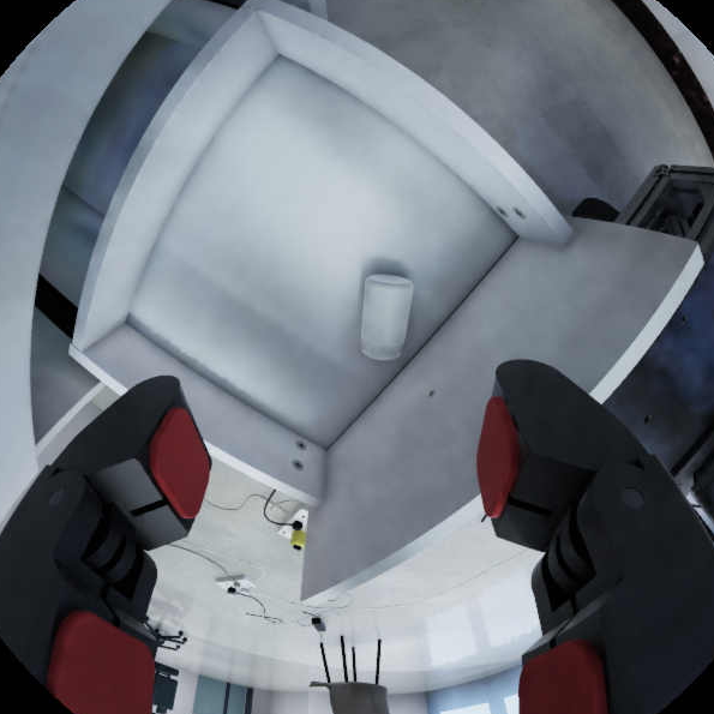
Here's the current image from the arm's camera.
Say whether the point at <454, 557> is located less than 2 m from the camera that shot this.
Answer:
Yes.
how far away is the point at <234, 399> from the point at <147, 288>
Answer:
0.155 m.
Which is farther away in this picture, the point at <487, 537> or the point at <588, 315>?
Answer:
The point at <487, 537>.
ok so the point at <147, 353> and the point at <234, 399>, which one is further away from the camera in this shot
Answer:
The point at <234, 399>.
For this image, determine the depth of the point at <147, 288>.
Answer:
0.277 m.
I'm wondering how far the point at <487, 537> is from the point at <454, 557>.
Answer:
0.174 m.
